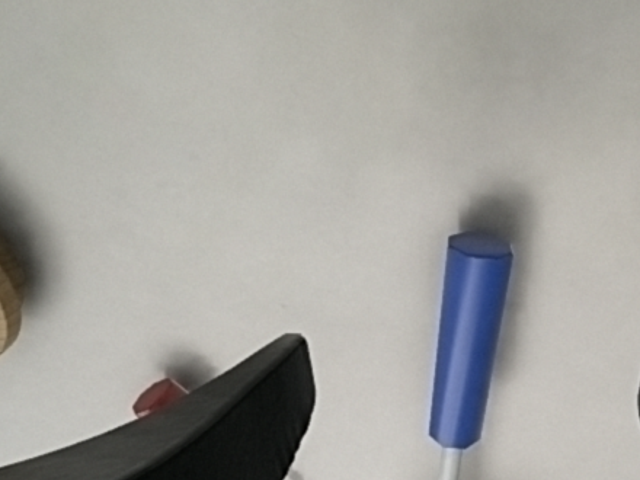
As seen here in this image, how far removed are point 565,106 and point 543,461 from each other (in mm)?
174

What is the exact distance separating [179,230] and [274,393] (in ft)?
0.328

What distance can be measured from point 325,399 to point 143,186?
0.109m

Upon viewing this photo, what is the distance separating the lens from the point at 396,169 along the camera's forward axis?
16.2cm

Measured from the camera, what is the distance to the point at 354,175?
6.58 inches

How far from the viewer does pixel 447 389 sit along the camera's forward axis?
165 mm

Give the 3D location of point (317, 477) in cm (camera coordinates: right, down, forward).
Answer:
(0.0, 12.8, 25.1)

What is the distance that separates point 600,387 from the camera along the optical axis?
0.582 ft

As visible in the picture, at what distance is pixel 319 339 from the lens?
0.670ft

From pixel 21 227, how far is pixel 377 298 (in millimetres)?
124

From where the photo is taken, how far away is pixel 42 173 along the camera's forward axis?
19.9 cm

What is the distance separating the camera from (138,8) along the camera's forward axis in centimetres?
16.4

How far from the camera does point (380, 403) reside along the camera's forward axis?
0.702ft

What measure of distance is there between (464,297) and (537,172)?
1.88 inches

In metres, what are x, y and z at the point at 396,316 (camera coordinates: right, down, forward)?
(0.032, 0.031, 0.189)

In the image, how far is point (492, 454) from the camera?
0.699 feet

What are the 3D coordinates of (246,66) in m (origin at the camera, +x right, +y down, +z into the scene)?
(-0.016, -0.047, 0.162)
